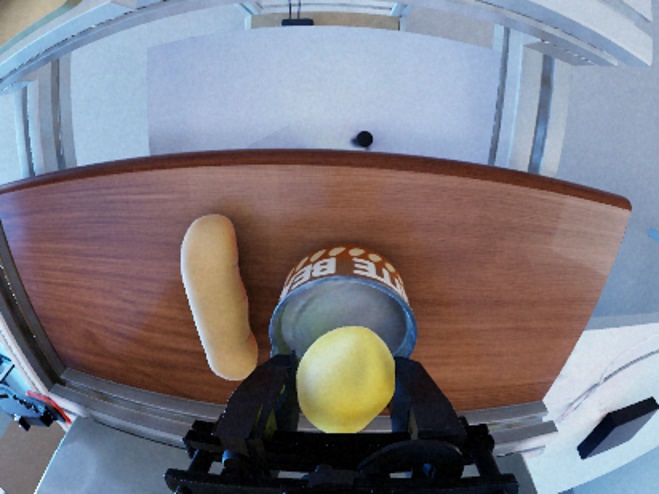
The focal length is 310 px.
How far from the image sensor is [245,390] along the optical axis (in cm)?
9.3

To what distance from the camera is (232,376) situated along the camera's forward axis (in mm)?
153

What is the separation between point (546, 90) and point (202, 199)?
7.68 inches

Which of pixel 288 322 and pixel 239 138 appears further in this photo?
pixel 239 138

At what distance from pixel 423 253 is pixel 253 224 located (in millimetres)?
84

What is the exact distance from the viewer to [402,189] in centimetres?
13.4

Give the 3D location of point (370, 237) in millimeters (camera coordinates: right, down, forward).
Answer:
(19, -5, 145)

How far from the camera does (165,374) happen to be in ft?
0.654

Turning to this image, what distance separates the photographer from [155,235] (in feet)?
0.490

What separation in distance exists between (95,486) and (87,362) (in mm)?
114

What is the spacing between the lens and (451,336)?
0.169 metres

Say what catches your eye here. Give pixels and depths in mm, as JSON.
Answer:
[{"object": "yellow lemon", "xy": [349, 362], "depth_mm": 96}, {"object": "bread", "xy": [218, 266], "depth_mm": 122}, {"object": "food can", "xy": [328, 258], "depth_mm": 135}]

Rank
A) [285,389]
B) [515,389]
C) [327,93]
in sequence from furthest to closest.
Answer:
[515,389] > [327,93] > [285,389]

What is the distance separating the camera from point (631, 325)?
241mm

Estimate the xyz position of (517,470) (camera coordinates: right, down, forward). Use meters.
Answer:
(0.134, 0.161, 0.151)

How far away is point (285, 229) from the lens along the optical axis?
0.145m

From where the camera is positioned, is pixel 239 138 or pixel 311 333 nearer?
pixel 311 333

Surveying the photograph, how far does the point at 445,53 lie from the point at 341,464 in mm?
192
